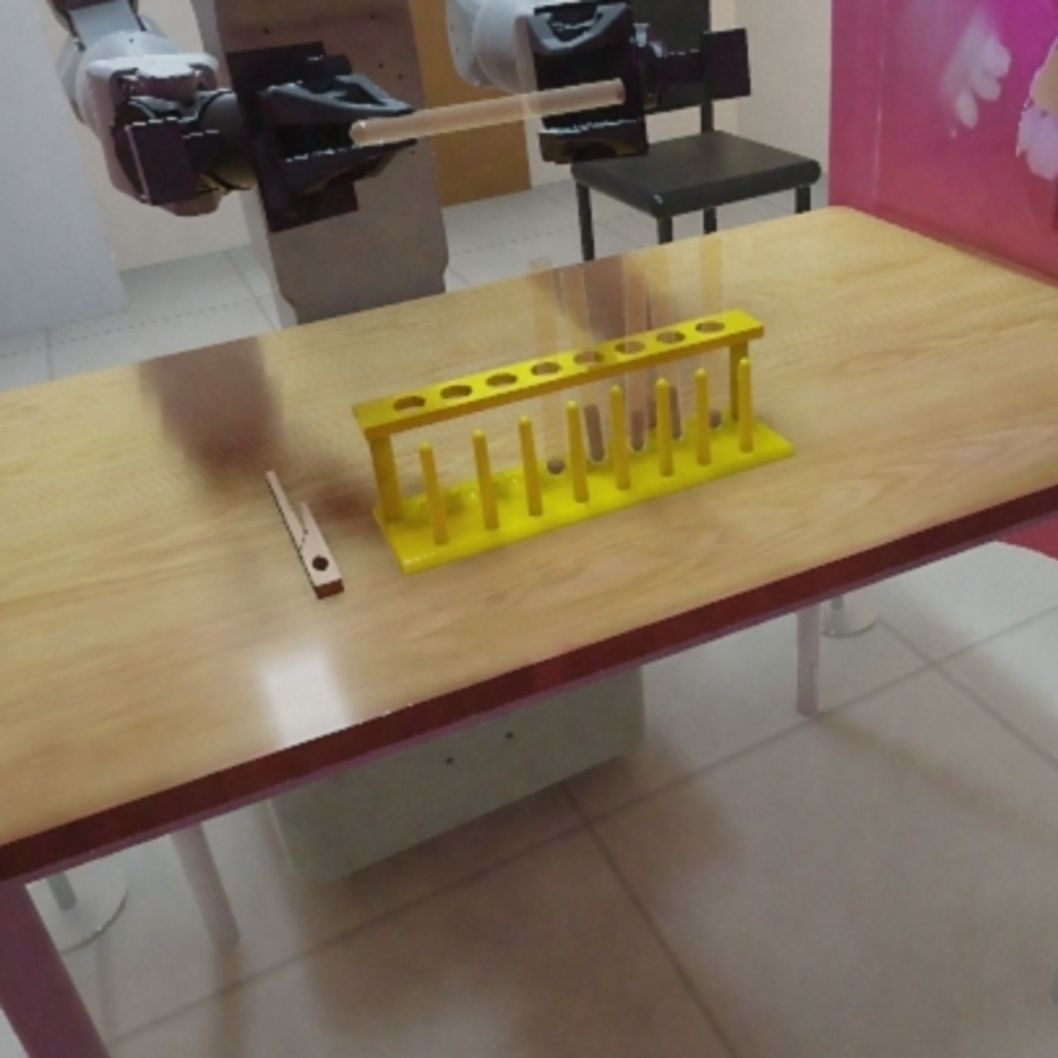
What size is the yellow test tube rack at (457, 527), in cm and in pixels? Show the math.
Real size ≈ 28.6 cm
Edges: (378, 491), (750, 398)
Size in pixels = √((750 - 378)² + (491 - 398)²) = 383 px
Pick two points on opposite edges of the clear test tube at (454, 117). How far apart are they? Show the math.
Real size ≈ 16.0 cm
Edges: (349, 135), (625, 89)
Size in pixels = √((625 - 349)² + (135 - 89)²) = 280 px
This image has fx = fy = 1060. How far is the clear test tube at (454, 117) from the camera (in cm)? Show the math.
Depth = focal length × real size / size in pixels = 1060 × 16.0 / 280 = 60.6 cm
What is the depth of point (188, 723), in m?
0.572
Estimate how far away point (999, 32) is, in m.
0.988
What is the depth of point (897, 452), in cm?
77.0
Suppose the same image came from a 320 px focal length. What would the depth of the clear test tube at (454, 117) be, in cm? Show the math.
Depth = focal length × real size / size in pixels = 320 × 16.0 / 280 = 18.3 cm
